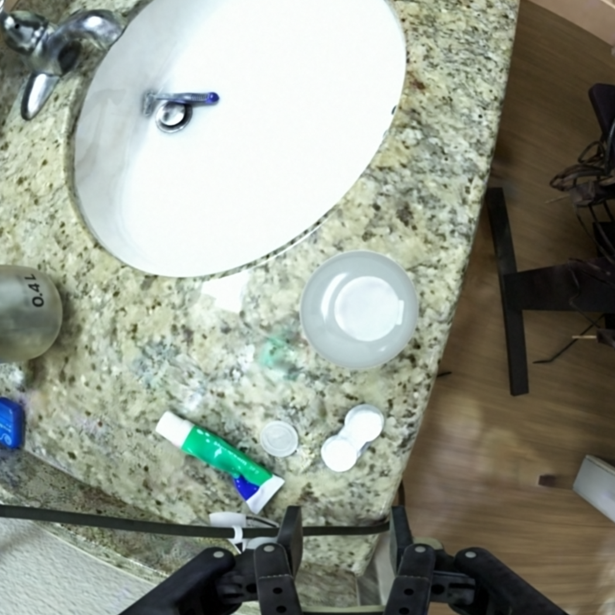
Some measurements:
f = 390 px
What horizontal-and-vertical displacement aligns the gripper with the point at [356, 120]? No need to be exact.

Right: 1 centimetre, up: 32 centimetres.

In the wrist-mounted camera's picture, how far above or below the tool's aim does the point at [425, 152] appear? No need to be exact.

Up: 24 centimetres.

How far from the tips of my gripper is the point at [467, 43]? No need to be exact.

42 centimetres.

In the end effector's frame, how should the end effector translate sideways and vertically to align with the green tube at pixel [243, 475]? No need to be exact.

It's 9 centimetres left and 3 centimetres down.

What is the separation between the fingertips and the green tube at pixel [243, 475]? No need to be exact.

16 centimetres.

